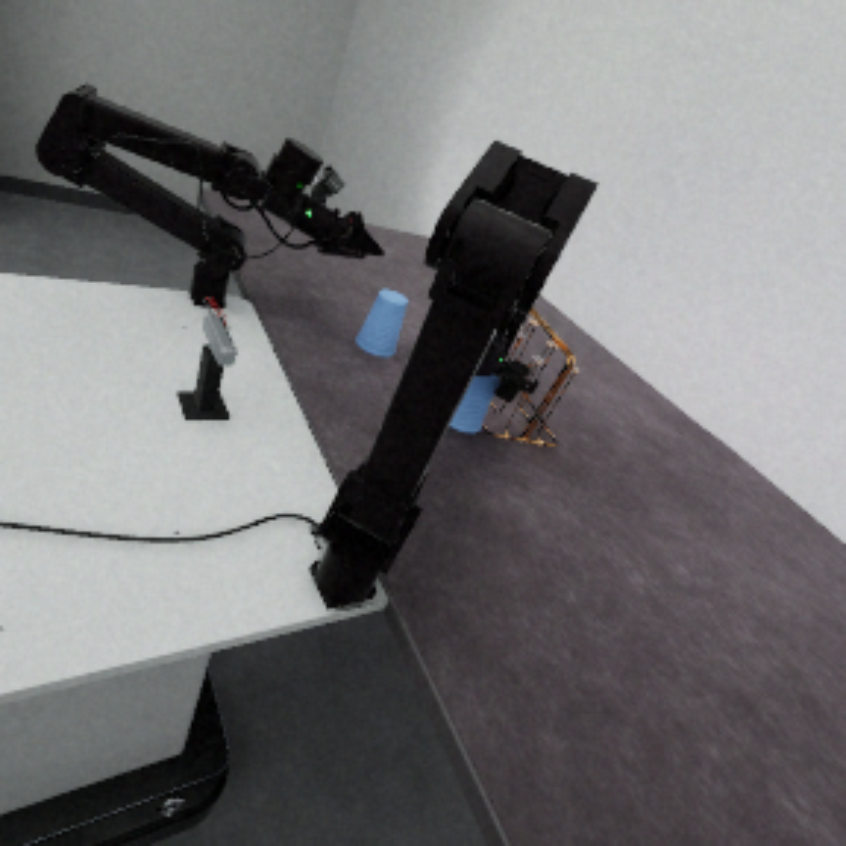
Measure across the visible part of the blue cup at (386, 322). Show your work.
Physical size: about 12.3 cm
Endpoints: (370, 355), (401, 294)
Apparent size = sqrt((401 - 370)^2 + (355 - 294)^2) = 68 px
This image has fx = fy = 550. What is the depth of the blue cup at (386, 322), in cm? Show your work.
Depth = focal length * physical size / apparent size = 550 * 12.3 / 68 = 99.5 cm
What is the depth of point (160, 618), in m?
0.495
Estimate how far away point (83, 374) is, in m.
0.723
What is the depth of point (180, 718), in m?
0.857
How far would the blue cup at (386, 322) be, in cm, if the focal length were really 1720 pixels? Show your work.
Depth = focal length * physical size / apparent size = 1720 * 12.3 / 68 = 311.1 cm
